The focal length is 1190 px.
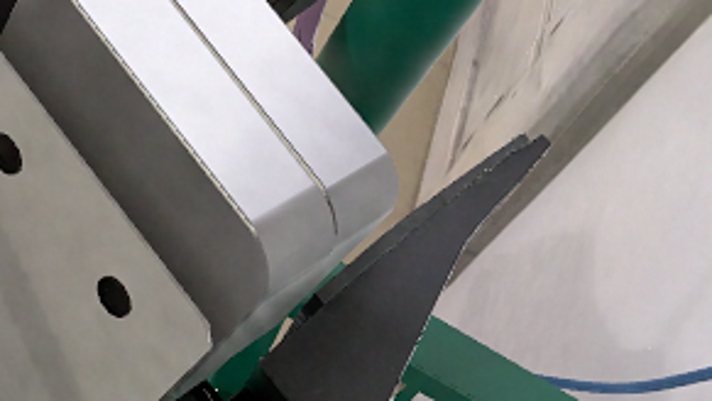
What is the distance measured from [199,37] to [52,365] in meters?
0.045

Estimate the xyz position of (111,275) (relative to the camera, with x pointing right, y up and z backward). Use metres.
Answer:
(-0.026, -0.008, -0.131)

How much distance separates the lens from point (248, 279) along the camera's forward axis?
0.402 ft

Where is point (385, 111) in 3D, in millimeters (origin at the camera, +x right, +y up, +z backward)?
(6, 18, -242)

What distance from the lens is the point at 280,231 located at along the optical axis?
0.397 ft

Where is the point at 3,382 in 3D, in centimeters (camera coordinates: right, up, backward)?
(-4.5, -2.3, -15.9)

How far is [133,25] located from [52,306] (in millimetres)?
37

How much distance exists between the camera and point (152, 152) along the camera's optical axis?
124 mm

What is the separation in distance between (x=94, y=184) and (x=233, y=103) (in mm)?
17

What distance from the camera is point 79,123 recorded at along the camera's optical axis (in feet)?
0.427

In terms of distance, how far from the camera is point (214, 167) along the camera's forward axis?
0.395ft

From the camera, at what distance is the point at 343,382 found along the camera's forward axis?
0.182 meters

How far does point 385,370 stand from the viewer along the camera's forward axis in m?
0.186

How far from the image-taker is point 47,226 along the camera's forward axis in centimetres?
13.5

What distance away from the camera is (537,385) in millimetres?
331
